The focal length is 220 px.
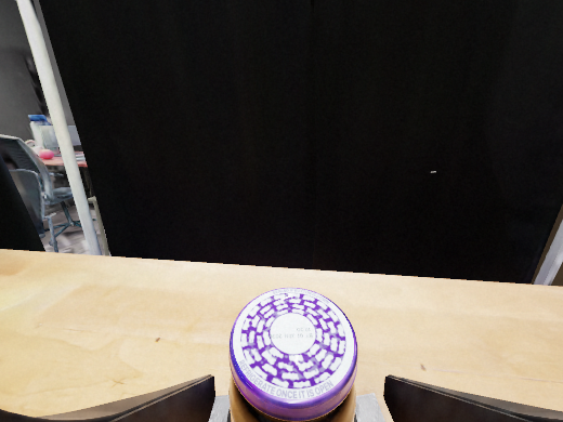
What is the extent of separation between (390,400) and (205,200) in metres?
0.63

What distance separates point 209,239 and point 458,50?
782 millimetres

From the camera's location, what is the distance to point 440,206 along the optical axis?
584mm

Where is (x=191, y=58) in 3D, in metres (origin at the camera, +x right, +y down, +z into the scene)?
(-0.209, -0.354, 0.490)

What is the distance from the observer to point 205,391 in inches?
3.45

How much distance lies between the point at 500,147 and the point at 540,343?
44.9 cm

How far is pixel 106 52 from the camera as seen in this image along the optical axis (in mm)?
466

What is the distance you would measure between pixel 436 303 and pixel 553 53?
559mm

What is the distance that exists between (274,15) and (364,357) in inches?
23.27

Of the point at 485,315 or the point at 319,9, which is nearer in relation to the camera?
the point at 485,315

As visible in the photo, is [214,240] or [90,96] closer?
[90,96]

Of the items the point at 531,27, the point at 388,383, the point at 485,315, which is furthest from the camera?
the point at 531,27

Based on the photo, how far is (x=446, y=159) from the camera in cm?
53.6

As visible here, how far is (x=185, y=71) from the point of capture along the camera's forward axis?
0.50 meters

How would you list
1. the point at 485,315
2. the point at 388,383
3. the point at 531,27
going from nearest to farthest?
the point at 388,383 < the point at 485,315 < the point at 531,27

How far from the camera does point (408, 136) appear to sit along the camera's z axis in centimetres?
52.4

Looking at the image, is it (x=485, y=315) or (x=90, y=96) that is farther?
(x=90, y=96)

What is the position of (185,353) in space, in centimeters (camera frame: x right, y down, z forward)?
(-10.5, 15.5, 25.0)

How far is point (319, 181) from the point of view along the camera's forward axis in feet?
2.07

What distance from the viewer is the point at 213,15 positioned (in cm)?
45.5

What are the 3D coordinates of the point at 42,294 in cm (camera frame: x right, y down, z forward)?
(-35.1, 12.1, 33.1)

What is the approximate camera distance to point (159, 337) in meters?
0.27

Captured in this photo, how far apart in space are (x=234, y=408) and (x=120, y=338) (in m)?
0.23
